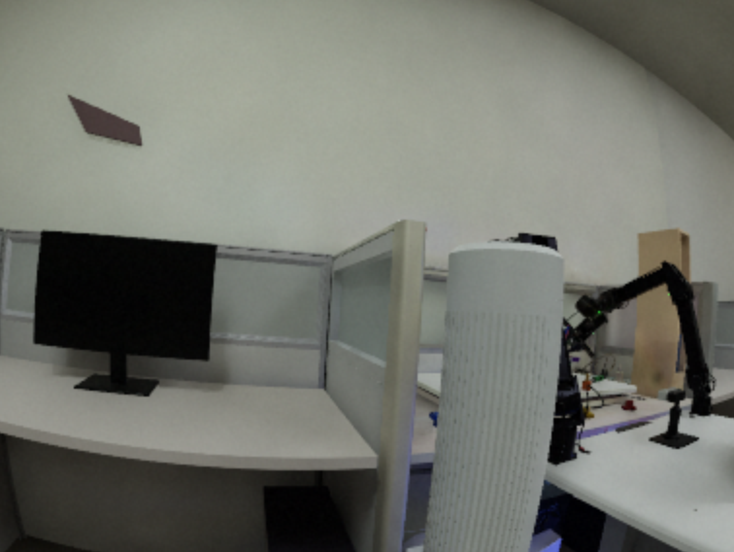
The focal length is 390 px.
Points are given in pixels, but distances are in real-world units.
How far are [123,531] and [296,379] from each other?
89.2cm

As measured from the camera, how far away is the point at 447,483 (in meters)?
0.42

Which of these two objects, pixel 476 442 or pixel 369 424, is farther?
pixel 369 424

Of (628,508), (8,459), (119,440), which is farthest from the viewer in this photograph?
(8,459)

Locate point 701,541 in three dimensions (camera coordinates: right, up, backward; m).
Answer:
(0.404, -0.315, -0.270)

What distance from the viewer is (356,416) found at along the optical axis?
884 millimetres

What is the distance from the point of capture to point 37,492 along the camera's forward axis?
923 mm

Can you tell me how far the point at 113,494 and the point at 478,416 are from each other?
4.333 feet

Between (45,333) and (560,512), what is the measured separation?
2003 mm

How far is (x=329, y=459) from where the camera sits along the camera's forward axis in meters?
0.65

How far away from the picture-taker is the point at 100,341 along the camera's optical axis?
88.9cm

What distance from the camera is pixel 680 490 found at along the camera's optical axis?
0.40 metres

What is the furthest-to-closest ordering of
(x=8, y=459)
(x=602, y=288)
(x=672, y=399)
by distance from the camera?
(x=602, y=288), (x=8, y=459), (x=672, y=399)

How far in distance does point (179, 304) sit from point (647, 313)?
1.57m

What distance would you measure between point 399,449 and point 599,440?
16.96 inches

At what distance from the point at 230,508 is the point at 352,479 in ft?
1.93

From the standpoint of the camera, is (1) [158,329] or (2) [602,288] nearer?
(1) [158,329]

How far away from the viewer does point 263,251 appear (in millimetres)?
1228

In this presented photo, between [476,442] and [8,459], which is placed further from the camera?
[8,459]

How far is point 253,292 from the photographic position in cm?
122.6

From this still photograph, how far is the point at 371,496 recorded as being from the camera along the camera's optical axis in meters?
0.73

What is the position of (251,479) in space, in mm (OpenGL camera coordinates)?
(-391, -678, -1160)

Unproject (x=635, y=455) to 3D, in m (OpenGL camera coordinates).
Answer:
(0.507, -0.334, -0.564)
